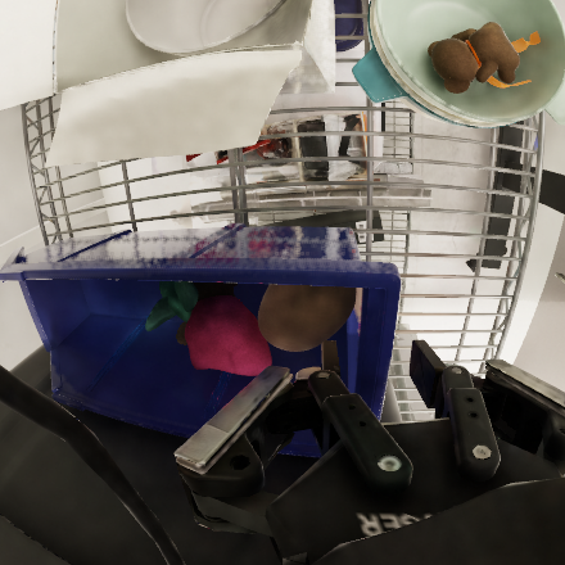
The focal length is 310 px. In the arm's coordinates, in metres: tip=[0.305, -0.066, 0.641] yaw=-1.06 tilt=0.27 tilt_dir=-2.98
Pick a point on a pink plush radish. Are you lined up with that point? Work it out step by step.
Pink plush radish: pixel (243, 351)
Where the gripper would land: (354, 183)
Offset right in the picture: about -0.091 m
Offset up in the picture: about -0.035 m
Picture right, in the arm's axes = (cos(yaw), sin(yaw)) = (cos(-1.06), sin(-1.06)) = (0.489, -0.872)
Picture up, in the arm's axes = (-sin(yaw), cos(yaw)) = (0.872, 0.489)
Move = offset right * picture right + offset up * picture up = -0.091 * (0.489, -0.872) + (-0.035) * (0.872, 0.489) = (-0.075, 0.062) m
Target = tip + move = (0.305, -0.066) + (-0.075, 0.062) = (0.230, -0.004) m
Length of the move = sqrt((-0.075)^2 + 0.062^2) = 0.097 m
Lined up (within 0.02 m)? 0.097 >= 0.02, so no
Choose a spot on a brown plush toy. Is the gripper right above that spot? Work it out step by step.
Brown plush toy: pixel (479, 50)
Where the gripper would land: (354, 183)
Offset right in the picture: about 0.063 m
Offset up in the picture: about 0.177 m
Picture right, in the arm's axes = (cos(yaw), sin(yaw)) = (cos(-1.06), sin(-1.06)) = (0.489, -0.872)
Picture up, in the arm's axes = (-sin(yaw), cos(yaw)) = (0.872, 0.489)
Move = offset right * picture right + offset up * picture up = 0.063 * (0.489, -0.872) + 0.177 * (0.872, 0.489) = (0.185, 0.032) m
Target = tip + move = (0.305, -0.066) + (0.185, 0.032) = (0.490, -0.034) m
Length of the move = sqrt(0.185^2 + 0.032^2) = 0.188 m
Lined up (within 0.02 m)? 0.188 >= 0.02, so no
